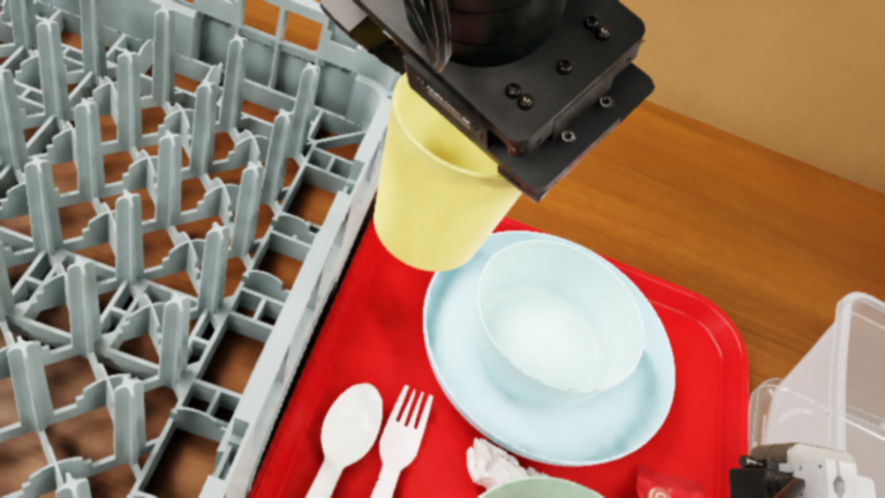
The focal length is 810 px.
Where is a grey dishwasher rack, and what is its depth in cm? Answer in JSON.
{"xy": [210, 35], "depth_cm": 63.5}
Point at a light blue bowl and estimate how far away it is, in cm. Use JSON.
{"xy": [546, 299], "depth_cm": 60.1}
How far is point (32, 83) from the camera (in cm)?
58.3
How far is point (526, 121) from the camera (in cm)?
27.5
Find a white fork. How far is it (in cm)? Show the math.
Location: (405, 451)
Edge pixels: (380, 438), (418, 451)
Size in pixels = √((418 - 380)² + (451 - 438)²) = 40 px
True size ≈ 2.5 cm
Distance = focal length × true size / size in pixels = 810 × 2.5 / 40 = 50.6 cm
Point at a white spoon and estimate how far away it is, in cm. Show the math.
Location: (365, 410)
Edge pixels: (321, 436), (368, 449)
Size in pixels = √((368 - 321)² + (449 - 436)²) = 49 px
True size ≈ 2.9 cm
Distance = focal length × true size / size in pixels = 810 × 2.9 / 49 = 47.9 cm
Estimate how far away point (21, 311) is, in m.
0.472
